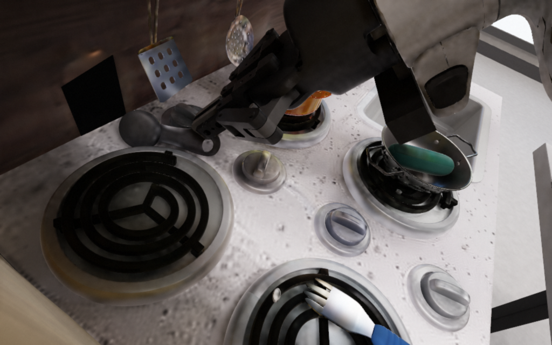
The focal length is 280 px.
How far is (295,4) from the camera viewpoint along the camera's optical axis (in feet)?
0.548

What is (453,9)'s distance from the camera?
0.445 feet

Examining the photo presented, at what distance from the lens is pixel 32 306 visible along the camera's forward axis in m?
0.062

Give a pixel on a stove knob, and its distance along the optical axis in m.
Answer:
(356, 230), 0.248 m

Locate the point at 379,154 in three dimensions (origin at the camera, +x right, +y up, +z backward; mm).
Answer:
(116, 20, -316)

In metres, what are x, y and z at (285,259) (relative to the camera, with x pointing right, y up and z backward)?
(0.008, -0.070, -0.230)

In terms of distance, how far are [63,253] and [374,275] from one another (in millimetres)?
231

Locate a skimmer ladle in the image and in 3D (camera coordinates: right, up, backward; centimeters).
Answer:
[237, 17], at (-3.6, 14.5, -26.4)

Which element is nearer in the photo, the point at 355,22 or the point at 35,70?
the point at 355,22

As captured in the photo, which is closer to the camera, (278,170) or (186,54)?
(278,170)

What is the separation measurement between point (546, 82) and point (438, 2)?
0.211ft

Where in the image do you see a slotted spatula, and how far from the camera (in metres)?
(158, 90), 0.220 metres

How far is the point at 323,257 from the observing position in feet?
0.783

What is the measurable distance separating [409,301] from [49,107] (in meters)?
0.327

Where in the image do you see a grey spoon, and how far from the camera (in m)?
(150, 132), 0.257 m

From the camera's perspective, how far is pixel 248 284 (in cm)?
21.0

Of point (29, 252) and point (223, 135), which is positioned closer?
point (29, 252)

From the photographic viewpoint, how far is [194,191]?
0.765ft

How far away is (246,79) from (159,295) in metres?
0.159

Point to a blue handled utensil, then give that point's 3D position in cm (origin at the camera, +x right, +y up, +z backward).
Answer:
[338,309], at (4.1, -9.1, -18.7)

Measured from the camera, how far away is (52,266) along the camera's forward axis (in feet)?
0.584

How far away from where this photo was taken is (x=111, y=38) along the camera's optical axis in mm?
230
